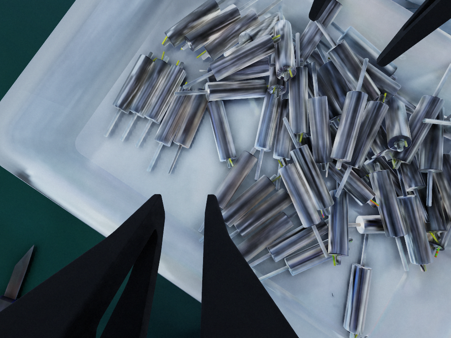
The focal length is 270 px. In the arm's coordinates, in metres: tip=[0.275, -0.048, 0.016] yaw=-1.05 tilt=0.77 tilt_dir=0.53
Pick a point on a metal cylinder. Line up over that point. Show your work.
Metal cylinder: pixel (314, 186)
Where the gripper would land: (206, 198)
Error right in the image ≈ 0.084 m
Error up in the image ≈ 0.010 m
Image right, in the arm's axes = (cos(yaw), sin(yaw)) = (cos(-1.05), sin(-1.05)) = (0.498, -0.867)
Image up, in the arm's axes = (-sin(yaw), cos(yaw)) = (0.867, 0.498)
Move = error right × image right + error up × image up = 0.084 × (0.498, -0.867) + 0.010 × (0.867, 0.498) = (0.051, -0.068) m
New position = tip + move = (0.275, -0.048) + (0.051, -0.068) = (0.326, -0.116) m
Length of the move = √(0.051² + (-0.068)²) = 0.085 m
Already lined up (within 0.02 m)? 0.085 ≥ 0.02, so no
